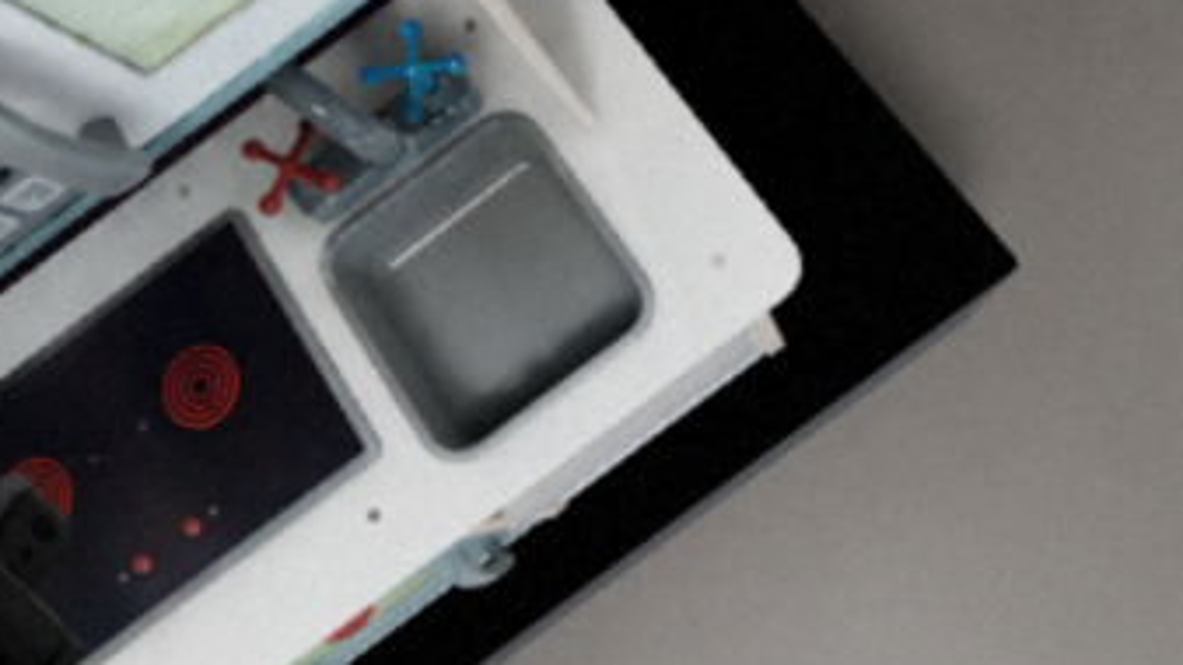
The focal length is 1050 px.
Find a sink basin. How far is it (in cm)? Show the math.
Pixel: (463, 348)
Edges: (375, 366), (594, 204)
Span in the image = sqrt((594 - 375)^2 + (366 - 204)^2) = 272 px
Actual span ≈ 16.2 cm
Distance = focal length * actual span / span in the image = 1050 * 16.2 / 272 = 62.5 cm
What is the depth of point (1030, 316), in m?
1.331
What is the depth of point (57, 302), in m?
0.676
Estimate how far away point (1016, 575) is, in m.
1.269
